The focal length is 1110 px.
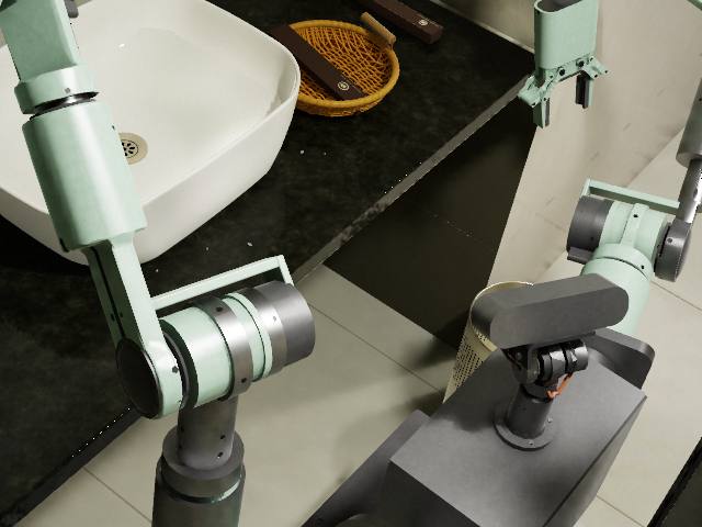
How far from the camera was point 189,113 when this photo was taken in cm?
155.4

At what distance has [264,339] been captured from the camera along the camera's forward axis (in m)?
0.812

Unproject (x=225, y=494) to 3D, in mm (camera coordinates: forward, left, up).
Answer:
(900, 102, -187)

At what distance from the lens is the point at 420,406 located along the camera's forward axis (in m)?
2.249

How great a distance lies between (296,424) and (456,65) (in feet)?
2.639

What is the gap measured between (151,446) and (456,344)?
2.204 ft

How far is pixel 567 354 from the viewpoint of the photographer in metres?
1.112

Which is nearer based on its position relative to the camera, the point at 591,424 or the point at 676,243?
the point at 591,424

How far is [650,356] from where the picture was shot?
1329 millimetres

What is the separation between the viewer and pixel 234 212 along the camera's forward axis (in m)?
1.481

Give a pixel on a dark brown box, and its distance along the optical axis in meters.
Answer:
[408,20], 1.800 meters

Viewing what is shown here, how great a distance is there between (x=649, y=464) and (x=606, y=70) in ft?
3.000

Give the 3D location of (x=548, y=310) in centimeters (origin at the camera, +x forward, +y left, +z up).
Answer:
(107.7, -19.2, -4.5)

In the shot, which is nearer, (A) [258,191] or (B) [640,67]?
(A) [258,191]

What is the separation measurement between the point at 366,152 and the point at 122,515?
2.806 feet

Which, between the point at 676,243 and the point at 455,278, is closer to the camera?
the point at 676,243

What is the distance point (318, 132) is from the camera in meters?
1.614

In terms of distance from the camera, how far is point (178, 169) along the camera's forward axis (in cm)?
147.8
